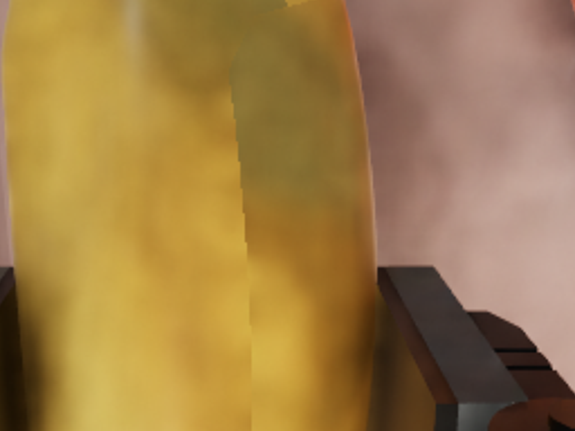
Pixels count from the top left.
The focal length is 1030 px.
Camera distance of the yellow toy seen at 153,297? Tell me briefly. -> Estimated at 8.3 cm.
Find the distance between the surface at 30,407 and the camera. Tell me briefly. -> Somewhere near 9.7 cm.
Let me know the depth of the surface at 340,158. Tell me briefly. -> Roughly 8.9 cm from the viewpoint.
